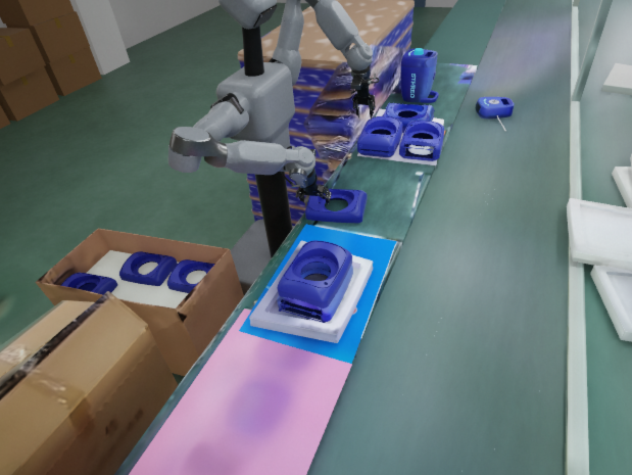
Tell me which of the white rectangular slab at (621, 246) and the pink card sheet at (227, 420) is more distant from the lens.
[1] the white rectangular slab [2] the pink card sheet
1
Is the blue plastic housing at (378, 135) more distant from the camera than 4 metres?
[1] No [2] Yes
1
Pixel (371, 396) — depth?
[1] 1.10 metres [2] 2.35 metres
1
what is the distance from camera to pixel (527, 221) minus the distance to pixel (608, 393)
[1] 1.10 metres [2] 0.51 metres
2
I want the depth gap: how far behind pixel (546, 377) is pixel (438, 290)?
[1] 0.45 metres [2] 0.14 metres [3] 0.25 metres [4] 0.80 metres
3
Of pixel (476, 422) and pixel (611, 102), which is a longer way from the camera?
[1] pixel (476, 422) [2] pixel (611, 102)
2
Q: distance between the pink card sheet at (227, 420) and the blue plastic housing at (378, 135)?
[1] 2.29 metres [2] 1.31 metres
2
